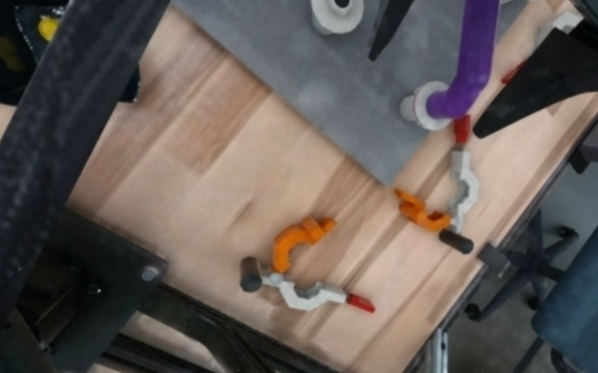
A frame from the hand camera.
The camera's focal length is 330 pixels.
[request] Can you tell how far the long bent purple pipe at [445, 100] is from the camera?
[reply] ~0.242 m
[request] Distance from camera to the clamp at [310, 299]: does it exceed 0.2 m? True or false?
[reply] true
[request] hey which is further back, pixel [323, 219] or pixel [595, 360]
[reply] pixel [595, 360]
[request] What's the camera's distance to pixel [309, 181]?
[reply] ~0.331 m
